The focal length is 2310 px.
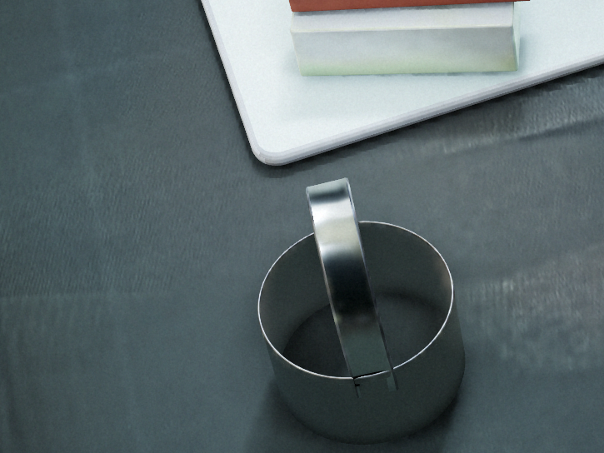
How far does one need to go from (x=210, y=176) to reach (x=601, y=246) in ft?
0.417

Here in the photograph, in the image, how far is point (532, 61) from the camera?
735 millimetres

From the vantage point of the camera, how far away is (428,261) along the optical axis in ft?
2.195

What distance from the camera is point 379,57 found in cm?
73.3

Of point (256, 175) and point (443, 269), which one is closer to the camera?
point (443, 269)

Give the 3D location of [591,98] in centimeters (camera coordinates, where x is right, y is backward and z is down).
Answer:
(9.1, -73.0, -4.0)

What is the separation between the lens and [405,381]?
2.111ft

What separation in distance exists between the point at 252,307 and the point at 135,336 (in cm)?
3.6

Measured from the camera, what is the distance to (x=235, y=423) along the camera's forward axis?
26.59 inches

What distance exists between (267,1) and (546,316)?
157mm

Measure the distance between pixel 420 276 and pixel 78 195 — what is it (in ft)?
0.404

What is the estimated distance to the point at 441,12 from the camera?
72.3 centimetres

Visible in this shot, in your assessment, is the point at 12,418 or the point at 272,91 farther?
the point at 272,91

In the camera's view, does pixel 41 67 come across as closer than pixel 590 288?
No

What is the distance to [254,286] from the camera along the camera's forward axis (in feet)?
2.313

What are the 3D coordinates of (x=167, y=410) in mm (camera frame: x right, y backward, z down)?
(-40, -682, 54)

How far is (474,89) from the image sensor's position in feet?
2.400

